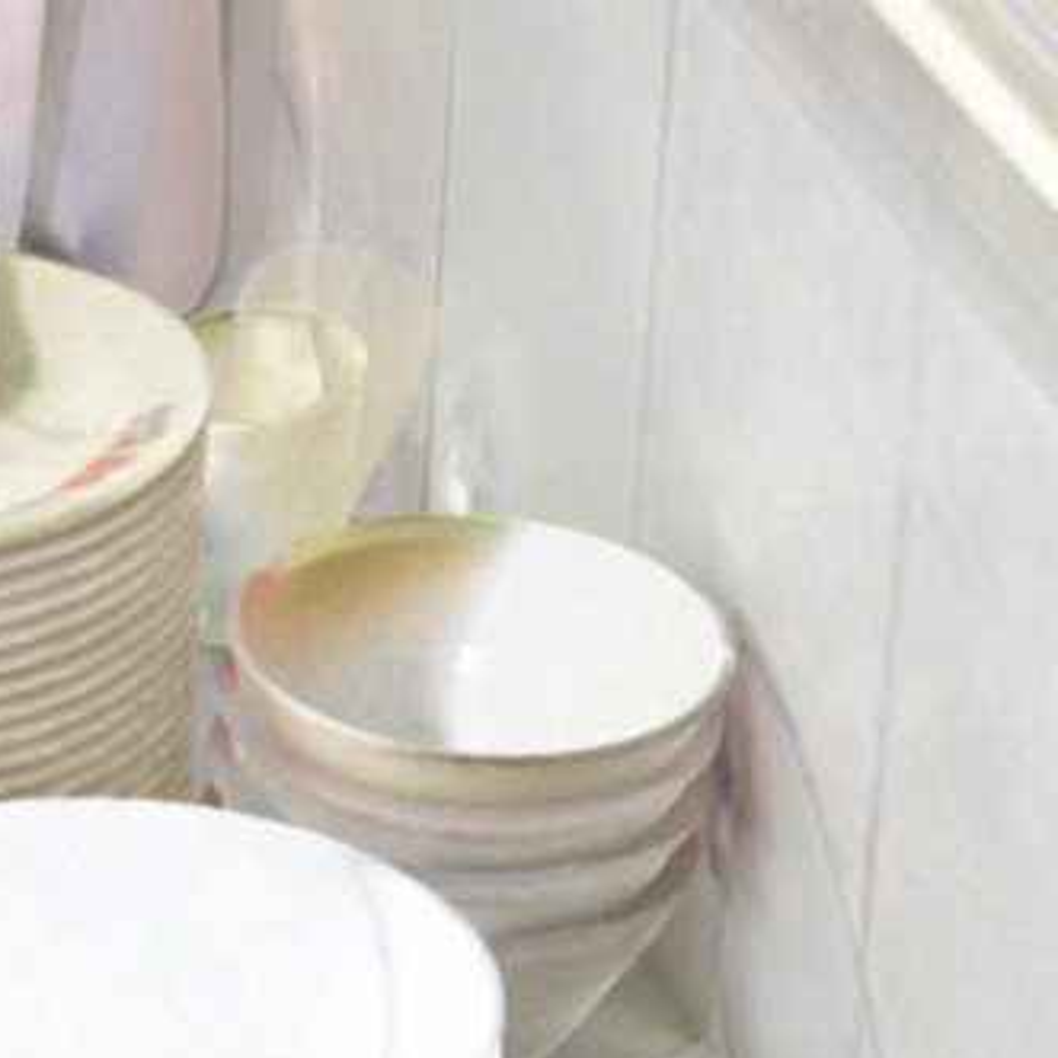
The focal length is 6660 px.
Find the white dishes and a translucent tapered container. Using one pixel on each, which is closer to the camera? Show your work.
White dishes: pixel (340, 1053), depth ≈ 172.9 cm
Translucent tapered container: pixel (356, 289), depth ≈ 206.2 cm
Depths: 172.9 < 206.2
Closer to the camera: white dishes
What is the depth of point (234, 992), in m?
1.75
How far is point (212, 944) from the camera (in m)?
1.75
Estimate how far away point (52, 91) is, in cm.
222.0
